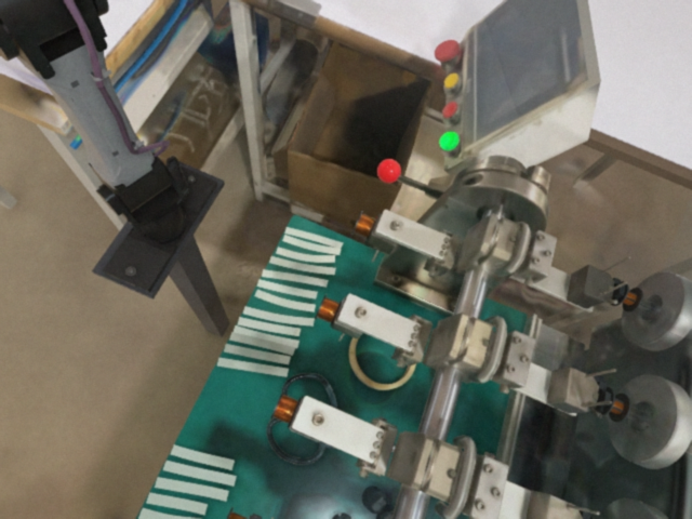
Q1. For this image, determine the depth of point (317, 142).
A1. 1.47 m.

Q2. Estimate, in the real 3D scene, the distance from point (360, 144) to point (332, 104).
A2. 0.17 m.

Q3. I'm trying to figure out if point (217, 466) or point (360, 144) is closer to the camera. Which?
A3. Point (217, 466).

Q4. what depth is point (314, 279) at
A4. 0.69 m.

Q5. distance camera point (383, 127)
A5. 1.51 m.

